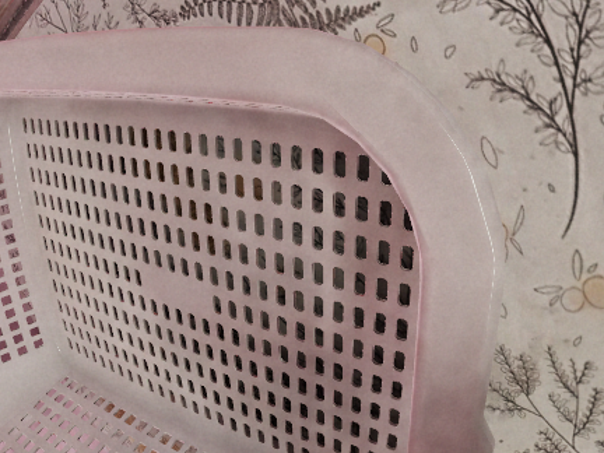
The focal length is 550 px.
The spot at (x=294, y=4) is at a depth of 19.5 centimeters.
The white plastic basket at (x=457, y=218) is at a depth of 7.7 centimeters.
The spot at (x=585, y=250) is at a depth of 16.8 centimeters.
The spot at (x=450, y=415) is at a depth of 9.0 centimeters.
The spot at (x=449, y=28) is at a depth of 16.8 centimeters.
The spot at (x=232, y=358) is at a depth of 27.1 centimeters.
